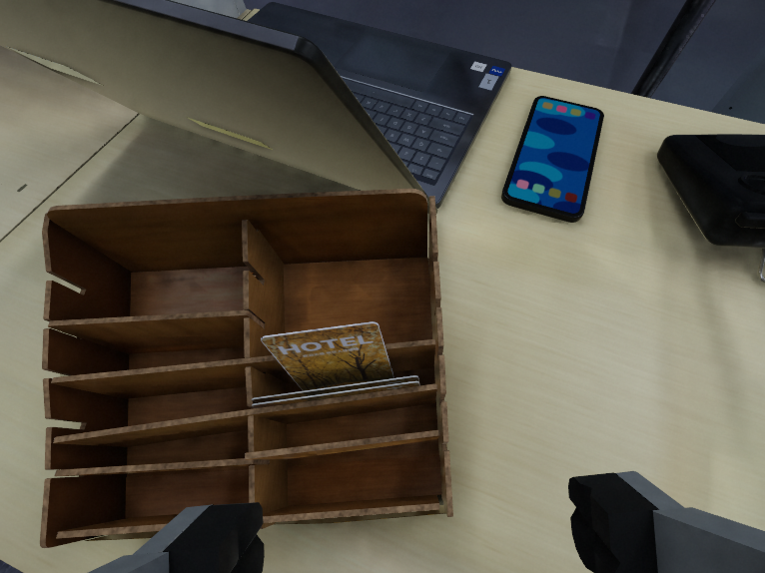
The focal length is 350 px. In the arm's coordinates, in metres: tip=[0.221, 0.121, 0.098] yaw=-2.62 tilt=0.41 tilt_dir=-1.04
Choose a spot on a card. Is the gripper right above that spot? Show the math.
Card: at (266, 404)
Where the gripper would land: (424, 481)
Error right in the image ≈ -0.078 m
Error up in the image ≈ 0.043 m
Image right, in the arm's axes = (cos(yaw), sin(yaw)) = (cos(-2.62), sin(-2.62)) = (-0.867, -0.498)
Image up, in the arm's axes = (-sin(yaw), cos(yaw)) = (0.498, -0.867)
Move = error right × image right + error up × image up = -0.078 × (-0.867, -0.498) + 0.043 × (0.498, -0.867) = (0.089, 0.002) m
Goal = tip + move = (0.221, 0.121) + (0.089, 0.002) = (0.310, 0.123) m
Distance to move = √(0.089² + 0.002²) = 0.089 m
Lined up (within 0.02 m)? 0.089 ≥ 0.02, so no
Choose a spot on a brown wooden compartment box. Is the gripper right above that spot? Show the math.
Brown wooden compartment box: at (162, 379)
Where the gripper would land: (424, 481)
Error right in the image ≈ -0.140 m
Error up in the image ≈ 0.062 m
Image right, in the arm's axes = (cos(yaw), sin(yaw)) = (cos(-2.62), sin(-2.62)) = (-0.867, -0.498)
Image up, in the arm's axes = (-sin(yaw), cos(yaw)) = (0.498, -0.867)
Move = error right × image right + error up × image up = -0.140 × (-0.867, -0.498) + 0.062 × (0.498, -0.867) = (0.152, 0.016) m
Goal = tip + move = (0.221, 0.121) + (0.152, 0.016) = (0.373, 0.137) m
Distance to move = √(0.152² + 0.016²) = 0.153 m
Lined up (within 0.02 m)? 0.153 ≥ 0.02, so no
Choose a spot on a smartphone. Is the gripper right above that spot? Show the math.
Smartphone: at (566, 162)
Where the gripper would land: (424, 481)
Error right in the image ≈ 0.166 m
Error up in the image ≈ 0.278 m
Image right, in the arm's axes = (cos(yaw), sin(yaw)) = (cos(-2.62), sin(-2.62)) = (-0.867, -0.498)
Image up, in the arm's axes = (-sin(yaw), cos(yaw)) = (0.498, -0.867)
Move = error right × image right + error up × image up = 0.166 × (-0.867, -0.498) + 0.278 × (0.498, -0.867) = (-0.005, -0.324) m
Goal = tip + move = (0.221, 0.121) + (-0.005, -0.324) = (0.216, -0.203) m
Distance to move = √((-0.005)² + (-0.324)²) = 0.324 m
Lined up (within 0.02 m)? 0.324 ≥ 0.02, so no
